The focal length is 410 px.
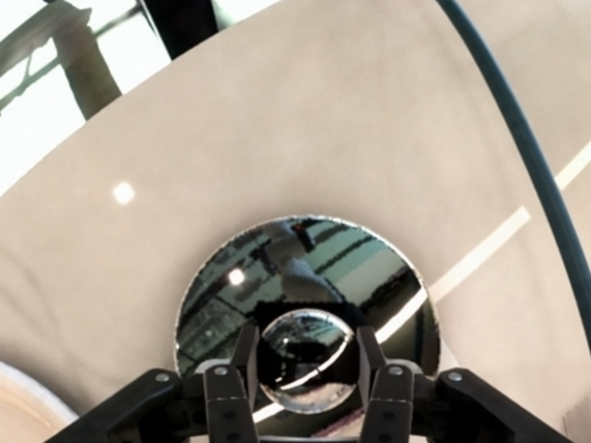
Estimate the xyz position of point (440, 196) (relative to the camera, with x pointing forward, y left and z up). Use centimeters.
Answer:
(22.7, -8.5, 1.5)

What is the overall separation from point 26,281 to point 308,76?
0.711 feet

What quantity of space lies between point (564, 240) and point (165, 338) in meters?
0.198

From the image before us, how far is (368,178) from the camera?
22.7 centimetres

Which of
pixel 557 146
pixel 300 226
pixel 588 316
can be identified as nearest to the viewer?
pixel 588 316

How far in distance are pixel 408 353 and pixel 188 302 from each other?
104mm

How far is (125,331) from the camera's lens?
0.210 meters

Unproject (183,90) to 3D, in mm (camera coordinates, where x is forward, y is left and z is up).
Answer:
(233, 68, 80)

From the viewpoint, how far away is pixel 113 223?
8.63 inches

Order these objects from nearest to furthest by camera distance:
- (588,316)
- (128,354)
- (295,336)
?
(588,316) → (295,336) → (128,354)

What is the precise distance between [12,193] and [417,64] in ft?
0.907

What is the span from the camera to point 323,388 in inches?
5.79

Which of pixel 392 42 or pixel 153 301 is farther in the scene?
pixel 392 42

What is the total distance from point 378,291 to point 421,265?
56 mm

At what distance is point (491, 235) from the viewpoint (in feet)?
0.736

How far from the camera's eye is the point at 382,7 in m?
0.248

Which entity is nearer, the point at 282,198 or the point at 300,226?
the point at 300,226

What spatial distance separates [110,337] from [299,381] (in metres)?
0.124

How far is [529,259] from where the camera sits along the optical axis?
0.731ft

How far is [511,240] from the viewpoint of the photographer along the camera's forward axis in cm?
22.4

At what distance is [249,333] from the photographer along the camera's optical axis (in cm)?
15.5

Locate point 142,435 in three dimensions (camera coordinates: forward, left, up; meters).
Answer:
(0.110, 0.049, -0.068)

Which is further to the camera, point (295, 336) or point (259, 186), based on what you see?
point (259, 186)
